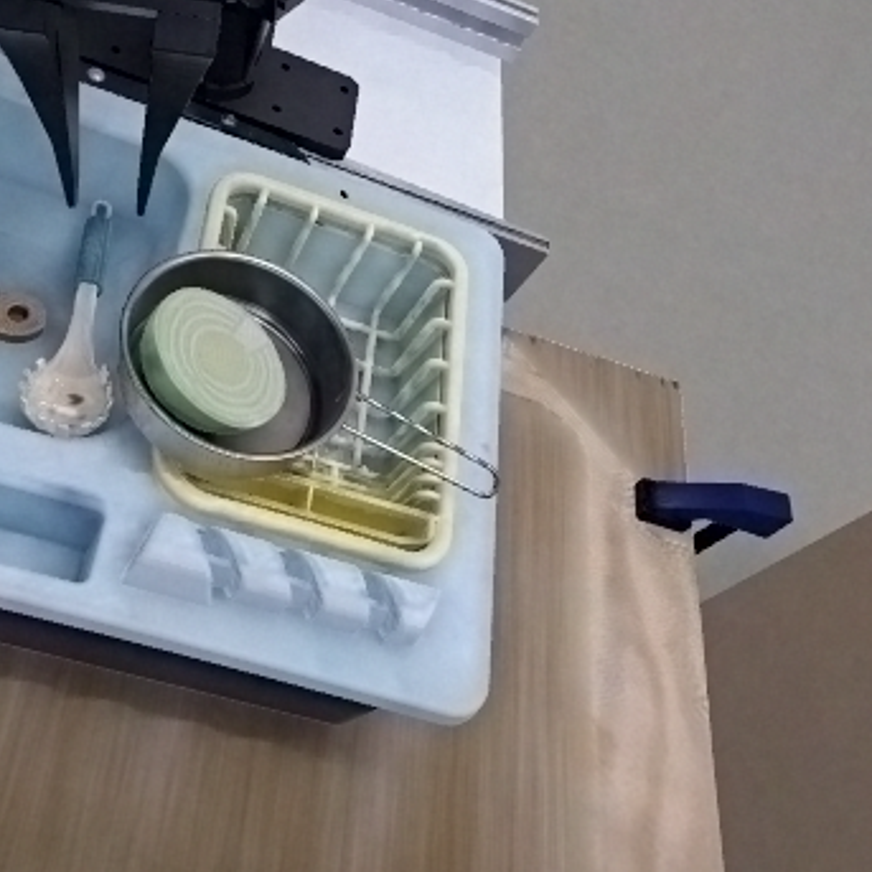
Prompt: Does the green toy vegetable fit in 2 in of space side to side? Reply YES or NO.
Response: NO

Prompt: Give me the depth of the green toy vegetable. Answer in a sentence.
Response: The green toy vegetable lies at roughly 15.2 in from the camera.

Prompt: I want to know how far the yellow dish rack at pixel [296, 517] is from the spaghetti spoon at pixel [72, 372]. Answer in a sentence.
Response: The real-world distance between the yellow dish rack at pixel [296, 517] and the spaghetti spoon at pixel [72, 372] is approximately 4.6 in.

